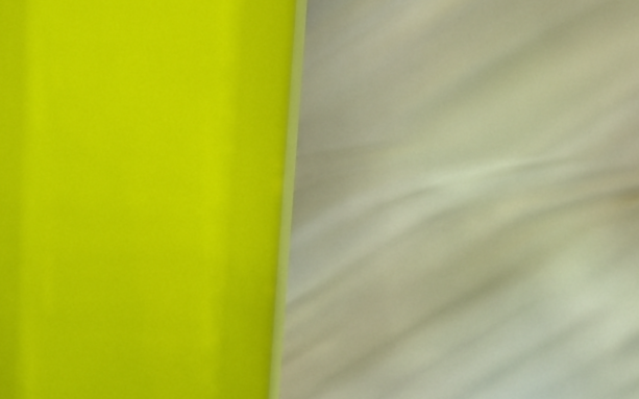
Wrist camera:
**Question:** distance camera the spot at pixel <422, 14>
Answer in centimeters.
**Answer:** 21.7 cm.

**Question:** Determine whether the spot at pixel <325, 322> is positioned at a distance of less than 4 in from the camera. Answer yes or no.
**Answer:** No.

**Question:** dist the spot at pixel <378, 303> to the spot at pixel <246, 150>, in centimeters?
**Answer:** 10.7 cm.

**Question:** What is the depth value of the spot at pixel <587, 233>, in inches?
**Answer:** 8.9 in.

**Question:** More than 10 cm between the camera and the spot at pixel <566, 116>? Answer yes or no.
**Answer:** Yes.

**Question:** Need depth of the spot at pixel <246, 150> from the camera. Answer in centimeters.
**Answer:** 12.2 cm.

